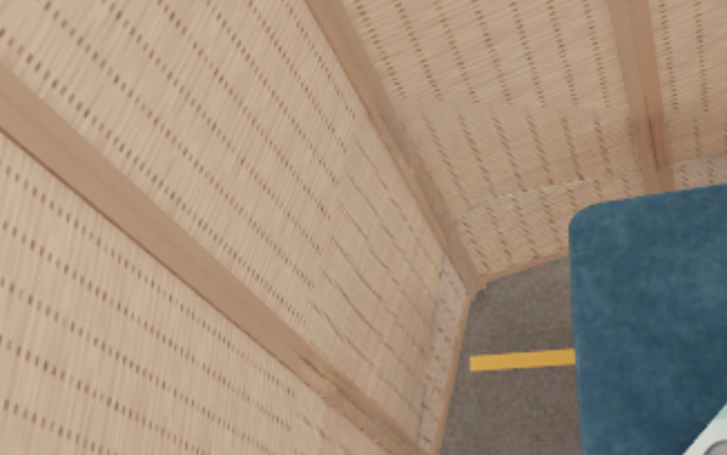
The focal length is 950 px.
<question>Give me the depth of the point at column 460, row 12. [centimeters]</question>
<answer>164 cm</answer>
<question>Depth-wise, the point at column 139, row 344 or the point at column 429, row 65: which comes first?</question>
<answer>The point at column 139, row 344</answer>
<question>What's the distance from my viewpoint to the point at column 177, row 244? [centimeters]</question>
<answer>131 cm</answer>
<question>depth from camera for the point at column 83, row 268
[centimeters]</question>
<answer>113 cm</answer>
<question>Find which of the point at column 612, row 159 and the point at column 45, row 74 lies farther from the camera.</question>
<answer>The point at column 612, row 159</answer>
